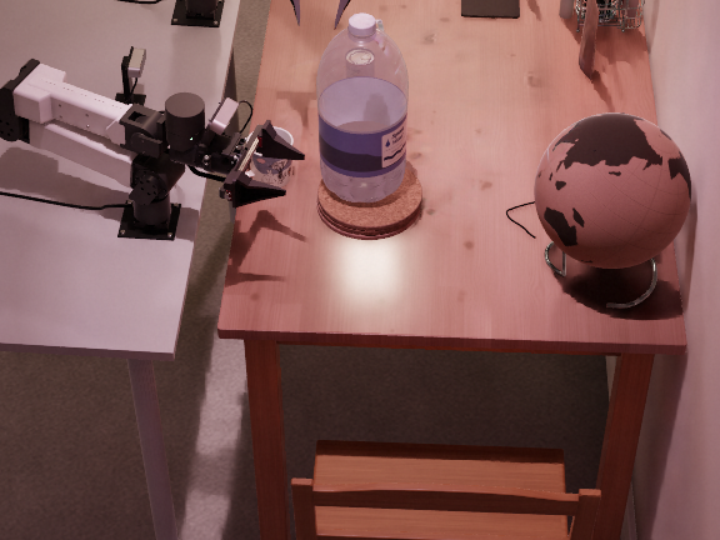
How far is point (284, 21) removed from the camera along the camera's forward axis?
306.5cm

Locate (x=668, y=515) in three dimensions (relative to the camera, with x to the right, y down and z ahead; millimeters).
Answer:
(517, 412, 2590)

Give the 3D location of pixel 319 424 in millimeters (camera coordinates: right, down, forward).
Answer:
(-86, 328, 3287)

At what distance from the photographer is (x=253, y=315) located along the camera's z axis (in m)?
2.485

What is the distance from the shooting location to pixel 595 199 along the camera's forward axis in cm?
233.2

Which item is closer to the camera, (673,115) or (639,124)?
(639,124)

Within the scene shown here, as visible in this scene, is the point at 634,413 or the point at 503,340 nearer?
the point at 503,340

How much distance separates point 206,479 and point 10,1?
1.037m

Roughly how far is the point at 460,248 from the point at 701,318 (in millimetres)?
448

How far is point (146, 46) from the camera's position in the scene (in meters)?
2.962

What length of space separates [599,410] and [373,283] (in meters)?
0.958

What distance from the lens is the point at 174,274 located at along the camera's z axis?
2525 mm

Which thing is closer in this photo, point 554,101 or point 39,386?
point 554,101

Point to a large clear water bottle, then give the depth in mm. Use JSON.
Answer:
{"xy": [368, 126], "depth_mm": 2487}

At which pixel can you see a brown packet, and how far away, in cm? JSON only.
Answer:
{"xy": [591, 6], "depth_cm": 287.0}

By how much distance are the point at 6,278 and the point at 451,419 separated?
114.0 cm

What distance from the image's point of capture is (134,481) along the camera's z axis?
10.431 feet

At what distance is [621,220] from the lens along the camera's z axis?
2.333 m

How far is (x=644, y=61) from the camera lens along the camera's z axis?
2.967 meters
